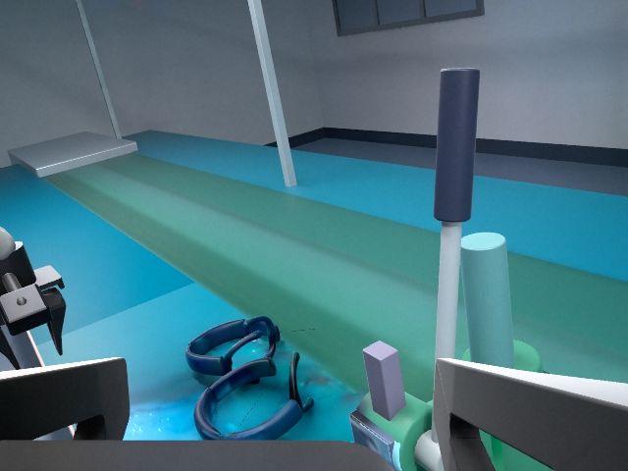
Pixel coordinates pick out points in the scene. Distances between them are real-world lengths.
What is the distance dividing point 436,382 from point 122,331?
1.12 m

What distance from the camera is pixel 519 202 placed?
143.4 cm

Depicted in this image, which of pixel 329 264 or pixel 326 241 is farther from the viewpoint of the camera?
pixel 326 241

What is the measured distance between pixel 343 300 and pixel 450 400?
1.01 m

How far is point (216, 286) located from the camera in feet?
4.25

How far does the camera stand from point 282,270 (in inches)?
51.68

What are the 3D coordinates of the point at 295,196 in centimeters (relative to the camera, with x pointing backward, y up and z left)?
(-185.8, 12.3, 5.8)

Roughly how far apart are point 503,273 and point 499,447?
147 millimetres

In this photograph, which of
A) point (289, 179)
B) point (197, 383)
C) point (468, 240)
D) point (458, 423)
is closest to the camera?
point (458, 423)

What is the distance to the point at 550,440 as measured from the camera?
0.07 metres

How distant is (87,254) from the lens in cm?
167.4

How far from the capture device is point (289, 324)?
106.7 centimetres

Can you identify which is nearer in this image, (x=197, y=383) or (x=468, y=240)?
(x=468, y=240)

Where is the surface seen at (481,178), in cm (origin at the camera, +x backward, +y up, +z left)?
(-167.8, 16.5, -48.0)

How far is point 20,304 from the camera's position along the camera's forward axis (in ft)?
1.93

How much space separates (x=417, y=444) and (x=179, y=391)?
0.62 m

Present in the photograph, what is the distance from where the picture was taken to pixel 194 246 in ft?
5.17
